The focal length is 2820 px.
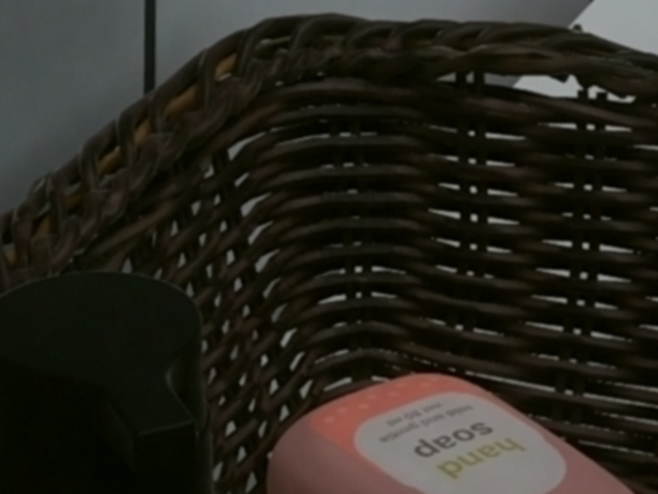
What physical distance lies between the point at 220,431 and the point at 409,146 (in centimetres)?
8.0

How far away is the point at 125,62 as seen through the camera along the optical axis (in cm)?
58.1

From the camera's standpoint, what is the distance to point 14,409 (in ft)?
1.235

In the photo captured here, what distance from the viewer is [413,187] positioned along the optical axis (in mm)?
612

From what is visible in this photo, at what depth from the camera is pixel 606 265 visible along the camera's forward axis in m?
0.600

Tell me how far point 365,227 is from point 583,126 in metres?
0.053

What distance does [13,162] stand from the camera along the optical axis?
54.3cm

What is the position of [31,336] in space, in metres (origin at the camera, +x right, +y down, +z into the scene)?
(-0.040, 0.012, 0.380)

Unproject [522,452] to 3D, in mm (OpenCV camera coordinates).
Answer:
(38, 41, 557)

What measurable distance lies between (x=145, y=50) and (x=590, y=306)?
4.32 inches

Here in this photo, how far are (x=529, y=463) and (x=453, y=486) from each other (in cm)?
1.7

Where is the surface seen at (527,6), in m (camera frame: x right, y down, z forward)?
(0.064, -0.077, 0.904)

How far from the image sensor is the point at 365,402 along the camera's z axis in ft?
1.886

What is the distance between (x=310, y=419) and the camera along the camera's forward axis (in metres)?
0.572

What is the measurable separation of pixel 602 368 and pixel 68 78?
133 mm

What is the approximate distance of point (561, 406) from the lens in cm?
60.5

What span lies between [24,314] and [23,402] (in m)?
0.016

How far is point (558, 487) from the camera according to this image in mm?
545
